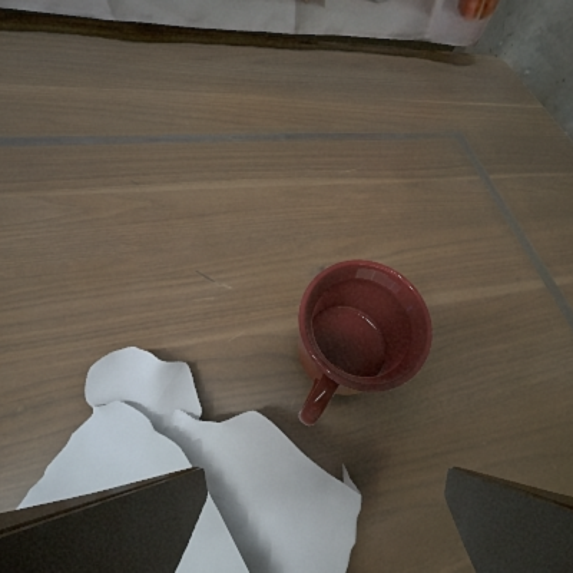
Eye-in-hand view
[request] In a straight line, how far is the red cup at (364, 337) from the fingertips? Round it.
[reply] About 18 cm
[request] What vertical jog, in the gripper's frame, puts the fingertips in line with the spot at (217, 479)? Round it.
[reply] Down: 9 cm
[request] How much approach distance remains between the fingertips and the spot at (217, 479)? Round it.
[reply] About 8 cm
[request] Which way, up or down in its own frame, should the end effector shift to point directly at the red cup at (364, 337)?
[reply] Down
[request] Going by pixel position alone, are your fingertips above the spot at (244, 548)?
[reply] Yes
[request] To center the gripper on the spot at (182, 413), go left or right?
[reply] Left
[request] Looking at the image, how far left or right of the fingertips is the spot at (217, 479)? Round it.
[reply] Left: 7 cm
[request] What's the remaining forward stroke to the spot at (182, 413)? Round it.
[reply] About 10 cm
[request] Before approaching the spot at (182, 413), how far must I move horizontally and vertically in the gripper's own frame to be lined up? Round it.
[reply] Left: 10 cm; down: 6 cm
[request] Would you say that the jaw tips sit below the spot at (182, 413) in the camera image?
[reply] Yes
